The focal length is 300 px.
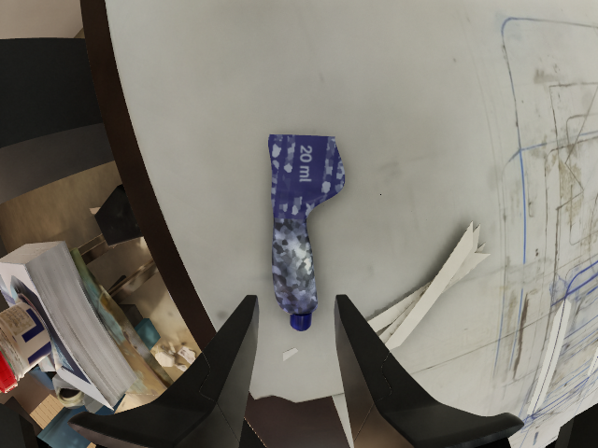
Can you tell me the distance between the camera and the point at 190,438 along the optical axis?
0.048m

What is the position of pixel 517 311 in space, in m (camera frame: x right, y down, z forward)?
(0.143, 0.057, 0.154)

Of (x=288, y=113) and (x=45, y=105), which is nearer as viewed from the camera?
(x=288, y=113)

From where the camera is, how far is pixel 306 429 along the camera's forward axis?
18.2 centimetres

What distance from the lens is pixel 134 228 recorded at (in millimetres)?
298

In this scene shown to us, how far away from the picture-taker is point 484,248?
14.0cm

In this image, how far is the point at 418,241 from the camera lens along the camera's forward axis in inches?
5.45

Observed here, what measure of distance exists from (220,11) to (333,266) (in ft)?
0.429

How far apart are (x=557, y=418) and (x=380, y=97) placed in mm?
418

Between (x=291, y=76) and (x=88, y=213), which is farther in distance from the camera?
(x=88, y=213)

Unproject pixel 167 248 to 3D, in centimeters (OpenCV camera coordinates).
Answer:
(-6.6, 1.2, 14.0)

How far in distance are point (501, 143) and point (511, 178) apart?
0.020 meters

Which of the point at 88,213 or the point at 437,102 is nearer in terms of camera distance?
the point at 437,102

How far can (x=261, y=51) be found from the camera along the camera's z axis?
0.113 meters

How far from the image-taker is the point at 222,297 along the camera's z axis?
0.146 m

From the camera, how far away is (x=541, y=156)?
125 mm

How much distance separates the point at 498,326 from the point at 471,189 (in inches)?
3.88
